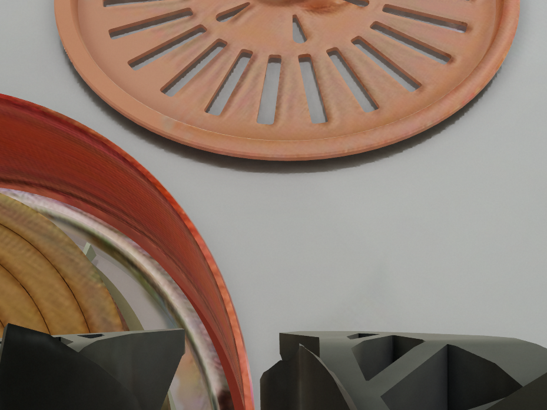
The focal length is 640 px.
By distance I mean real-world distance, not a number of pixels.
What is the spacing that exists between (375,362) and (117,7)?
186mm

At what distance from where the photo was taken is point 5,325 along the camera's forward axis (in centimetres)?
12.8

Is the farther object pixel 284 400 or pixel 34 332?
pixel 284 400

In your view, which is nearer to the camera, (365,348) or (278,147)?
(365,348)

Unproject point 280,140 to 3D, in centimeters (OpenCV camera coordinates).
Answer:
(0.2, -1.9, 19.2)

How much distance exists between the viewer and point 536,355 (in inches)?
2.43

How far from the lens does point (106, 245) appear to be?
160 mm

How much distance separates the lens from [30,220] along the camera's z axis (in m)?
0.141

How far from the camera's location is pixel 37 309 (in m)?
0.130

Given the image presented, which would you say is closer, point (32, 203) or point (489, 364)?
point (489, 364)

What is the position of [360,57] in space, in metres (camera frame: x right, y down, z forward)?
(0.029, -0.048, 0.210)

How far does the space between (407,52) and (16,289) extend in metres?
0.142

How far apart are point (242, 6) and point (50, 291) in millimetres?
133

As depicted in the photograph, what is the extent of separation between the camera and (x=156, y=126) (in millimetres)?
189

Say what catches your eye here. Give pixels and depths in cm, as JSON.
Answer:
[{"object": "pink slotted lid", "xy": [482, 12], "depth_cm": 22.1}]

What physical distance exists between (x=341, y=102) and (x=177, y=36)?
0.062 m

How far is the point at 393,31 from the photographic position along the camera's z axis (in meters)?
0.218

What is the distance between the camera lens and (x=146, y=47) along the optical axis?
214mm
